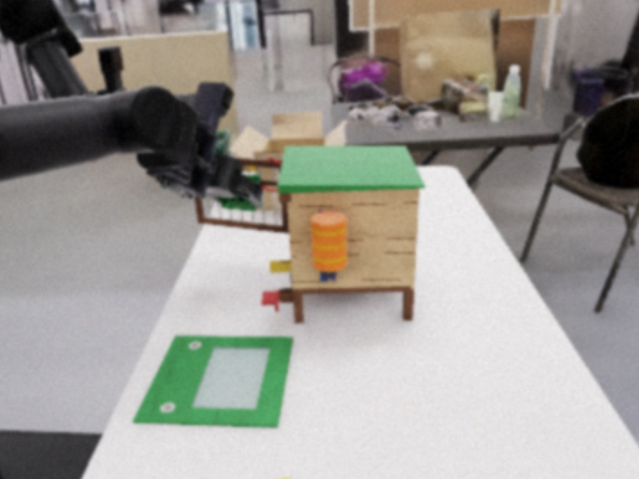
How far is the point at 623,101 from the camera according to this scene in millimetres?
2238

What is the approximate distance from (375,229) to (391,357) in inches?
6.83

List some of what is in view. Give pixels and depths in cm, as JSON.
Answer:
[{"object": "orange cylinder", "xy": [332, 249], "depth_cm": 72.9}, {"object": "panel", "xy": [251, 393], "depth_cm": 69.2}, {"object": "hutch", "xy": [382, 204], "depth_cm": 75.7}]

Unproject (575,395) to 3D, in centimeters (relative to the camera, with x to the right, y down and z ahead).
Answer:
(30.3, 18.6, 68.4)

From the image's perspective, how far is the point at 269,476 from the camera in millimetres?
580

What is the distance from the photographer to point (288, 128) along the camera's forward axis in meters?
1.414

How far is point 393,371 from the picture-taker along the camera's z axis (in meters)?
0.731

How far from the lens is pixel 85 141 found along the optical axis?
609 mm

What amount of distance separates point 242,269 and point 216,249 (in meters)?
0.103

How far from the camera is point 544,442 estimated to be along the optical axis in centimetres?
61.7

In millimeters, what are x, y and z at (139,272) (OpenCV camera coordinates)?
(-893, 164, 2733)

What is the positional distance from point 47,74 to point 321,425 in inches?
37.07

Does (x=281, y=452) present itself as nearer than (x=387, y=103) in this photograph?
Yes

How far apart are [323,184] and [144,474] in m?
0.407

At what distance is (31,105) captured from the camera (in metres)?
0.577

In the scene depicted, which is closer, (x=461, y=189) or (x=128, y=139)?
(x=128, y=139)

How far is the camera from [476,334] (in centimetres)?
80.3

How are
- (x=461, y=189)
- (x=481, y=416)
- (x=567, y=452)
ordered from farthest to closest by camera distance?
(x=461, y=189) > (x=481, y=416) > (x=567, y=452)
